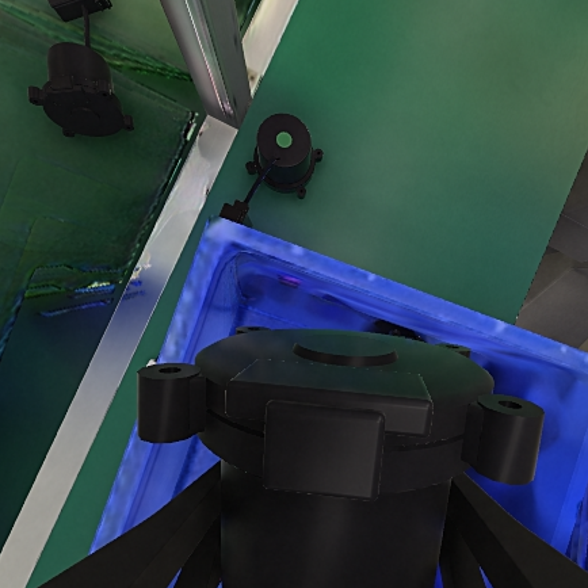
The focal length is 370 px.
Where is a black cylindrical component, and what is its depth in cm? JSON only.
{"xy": [305, 496], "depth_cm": 6.7}
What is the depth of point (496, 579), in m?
0.066
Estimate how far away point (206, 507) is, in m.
0.083
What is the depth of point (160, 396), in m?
0.065
